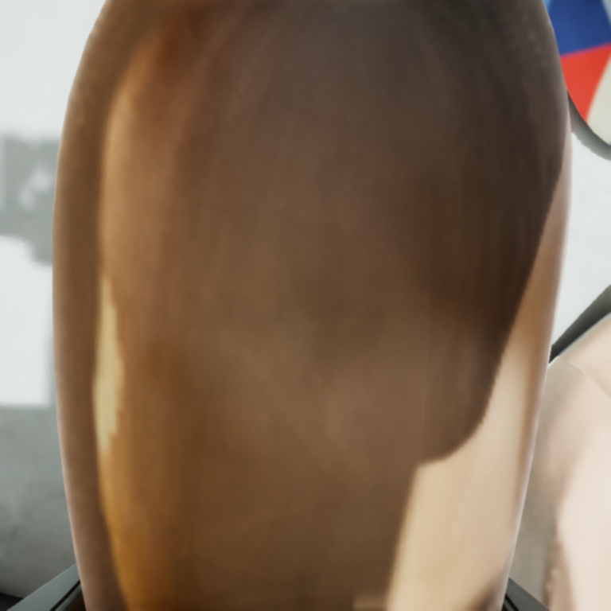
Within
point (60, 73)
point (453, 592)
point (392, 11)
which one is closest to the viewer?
point (392, 11)

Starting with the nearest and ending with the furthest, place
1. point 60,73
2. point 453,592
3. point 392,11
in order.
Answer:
point 392,11 < point 453,592 < point 60,73

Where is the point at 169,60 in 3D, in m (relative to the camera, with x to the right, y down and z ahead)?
(-0.010, -0.018, 0.039)

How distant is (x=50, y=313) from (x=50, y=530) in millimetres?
63

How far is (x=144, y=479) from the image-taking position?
0.054 m

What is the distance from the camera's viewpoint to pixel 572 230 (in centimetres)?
13.8

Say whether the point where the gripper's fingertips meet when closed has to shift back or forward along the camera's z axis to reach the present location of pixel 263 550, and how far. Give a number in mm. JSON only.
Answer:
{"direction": "back", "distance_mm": 33}

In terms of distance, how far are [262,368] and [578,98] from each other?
11.3cm

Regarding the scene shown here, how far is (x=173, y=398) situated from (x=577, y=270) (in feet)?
0.410

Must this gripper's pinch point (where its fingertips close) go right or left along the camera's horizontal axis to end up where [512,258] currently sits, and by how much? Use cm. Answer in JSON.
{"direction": "right", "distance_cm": 2.2}

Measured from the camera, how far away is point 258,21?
0.123ft

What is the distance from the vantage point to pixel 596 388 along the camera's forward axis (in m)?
0.128

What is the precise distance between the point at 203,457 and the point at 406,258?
2.8cm

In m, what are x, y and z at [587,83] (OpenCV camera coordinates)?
(0.063, -0.049, 0.118)

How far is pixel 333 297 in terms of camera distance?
49mm

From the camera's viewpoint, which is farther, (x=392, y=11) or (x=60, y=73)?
(x=60, y=73)

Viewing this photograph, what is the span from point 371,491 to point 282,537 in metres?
0.011

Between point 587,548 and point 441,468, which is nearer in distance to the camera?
point 441,468

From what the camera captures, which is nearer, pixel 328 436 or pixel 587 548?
pixel 328 436

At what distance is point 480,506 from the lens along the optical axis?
6.0cm

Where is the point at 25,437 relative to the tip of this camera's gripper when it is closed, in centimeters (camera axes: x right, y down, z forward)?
(-7.1, -1.5, 4.9)

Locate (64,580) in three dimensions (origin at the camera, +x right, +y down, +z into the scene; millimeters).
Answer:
(-35, 40, 78)

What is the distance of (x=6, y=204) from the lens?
122mm

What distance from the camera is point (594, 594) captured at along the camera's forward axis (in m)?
0.122

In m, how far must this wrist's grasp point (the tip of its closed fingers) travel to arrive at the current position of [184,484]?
0.049

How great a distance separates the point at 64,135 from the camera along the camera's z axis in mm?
47

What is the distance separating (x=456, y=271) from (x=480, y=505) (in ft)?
0.094
